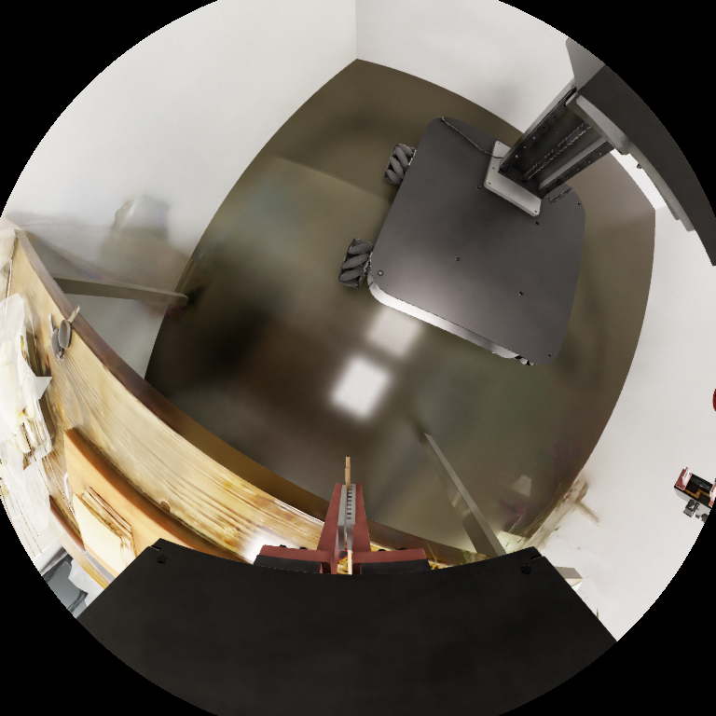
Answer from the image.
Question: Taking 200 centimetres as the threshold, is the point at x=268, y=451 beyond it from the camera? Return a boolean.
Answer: false

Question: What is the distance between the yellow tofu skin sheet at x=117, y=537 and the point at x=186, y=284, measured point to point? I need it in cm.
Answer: 94.7 centimetres

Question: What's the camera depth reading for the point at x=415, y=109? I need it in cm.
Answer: 76.8 centimetres

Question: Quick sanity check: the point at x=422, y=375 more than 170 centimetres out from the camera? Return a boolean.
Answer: false

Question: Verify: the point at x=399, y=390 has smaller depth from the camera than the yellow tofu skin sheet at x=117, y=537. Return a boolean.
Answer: false

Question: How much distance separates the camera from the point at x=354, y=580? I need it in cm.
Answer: 6.0 centimetres

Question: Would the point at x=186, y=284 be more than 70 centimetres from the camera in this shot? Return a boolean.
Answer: true

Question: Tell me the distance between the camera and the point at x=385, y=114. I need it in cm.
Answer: 77.4 centimetres

